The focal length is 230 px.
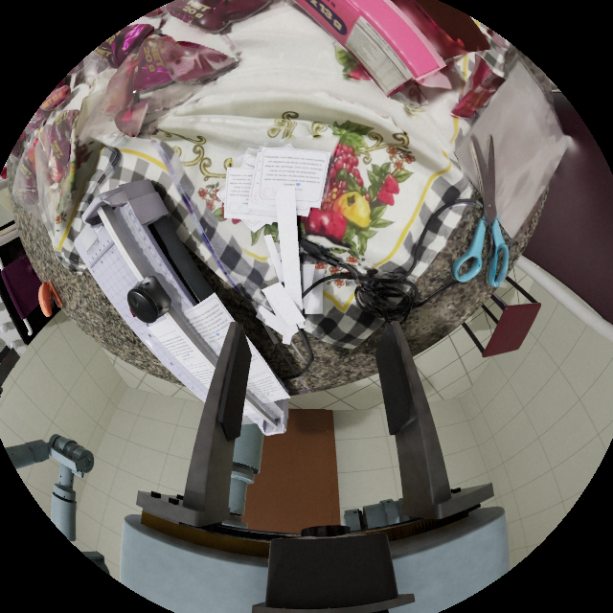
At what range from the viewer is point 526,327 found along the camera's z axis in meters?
0.764

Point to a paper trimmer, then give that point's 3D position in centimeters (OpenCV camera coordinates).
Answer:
[135,254], at (-16.1, -4.9, 17.1)

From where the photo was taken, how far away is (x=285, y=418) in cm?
33.6

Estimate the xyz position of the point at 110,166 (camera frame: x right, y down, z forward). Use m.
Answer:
(-0.242, -0.173, 0.171)

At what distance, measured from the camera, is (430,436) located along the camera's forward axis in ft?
0.231

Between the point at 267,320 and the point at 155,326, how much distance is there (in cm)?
14.4

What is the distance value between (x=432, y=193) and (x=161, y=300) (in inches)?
11.84

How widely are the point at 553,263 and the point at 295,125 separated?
18.32 inches

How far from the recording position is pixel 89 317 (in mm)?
306

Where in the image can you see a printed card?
[306, 185]

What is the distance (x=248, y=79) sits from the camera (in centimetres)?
13.8

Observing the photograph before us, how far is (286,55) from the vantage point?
0.124 metres

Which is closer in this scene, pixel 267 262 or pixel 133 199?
pixel 133 199

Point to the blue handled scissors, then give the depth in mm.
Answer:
(477, 243), 224 mm

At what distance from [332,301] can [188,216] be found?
200 millimetres

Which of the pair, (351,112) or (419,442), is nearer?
(419,442)

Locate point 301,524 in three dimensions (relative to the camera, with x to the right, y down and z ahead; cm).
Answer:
(-3.5, 143.4, 102.9)

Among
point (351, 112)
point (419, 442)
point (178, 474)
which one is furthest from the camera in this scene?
point (178, 474)

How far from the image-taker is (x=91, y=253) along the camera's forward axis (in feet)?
0.572

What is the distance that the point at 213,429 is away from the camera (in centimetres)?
7.4
